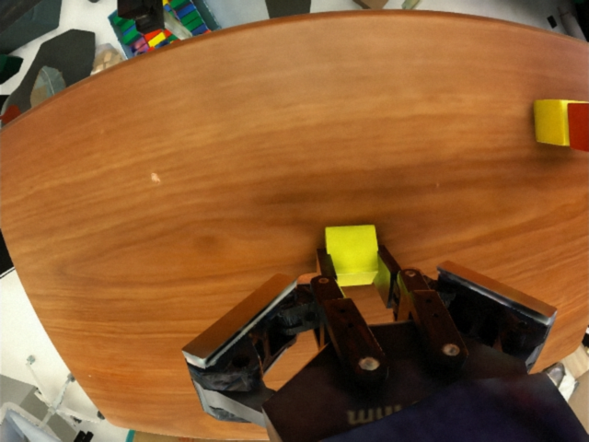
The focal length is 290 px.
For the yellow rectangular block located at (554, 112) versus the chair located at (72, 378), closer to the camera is the yellow rectangular block.
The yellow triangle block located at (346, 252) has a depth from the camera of 0.159 meters.
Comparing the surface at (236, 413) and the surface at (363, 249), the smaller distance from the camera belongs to the surface at (236, 413).
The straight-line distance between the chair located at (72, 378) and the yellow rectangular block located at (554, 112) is 2.092 meters.
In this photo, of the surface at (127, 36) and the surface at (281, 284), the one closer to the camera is the surface at (281, 284).
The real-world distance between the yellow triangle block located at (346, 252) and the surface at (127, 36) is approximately 0.990 meters.
